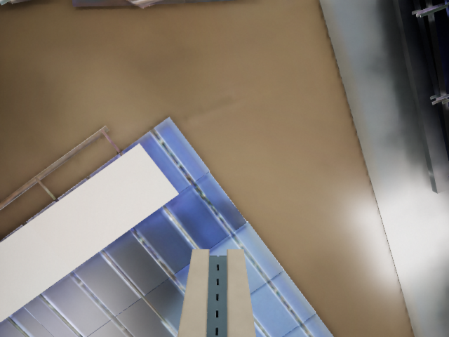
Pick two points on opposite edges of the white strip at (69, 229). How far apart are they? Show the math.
Real size ≈ 3.0 cm
Endpoints: (52, 205), (89, 258)
Apparent size = √((89 − 52)² + (258 − 205)²) = 65 px
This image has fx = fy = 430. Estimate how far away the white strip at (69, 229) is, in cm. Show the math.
Distance from the camera = focal length × real size / apparent size = 430 × 3.0 / 65 = 19.8 cm
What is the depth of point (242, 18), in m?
0.186
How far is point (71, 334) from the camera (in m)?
0.208
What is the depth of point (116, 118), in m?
0.189
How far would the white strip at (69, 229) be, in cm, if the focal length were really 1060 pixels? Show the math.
Distance from the camera = focal length × real size / apparent size = 1060 × 3.0 / 65 = 48.9 cm
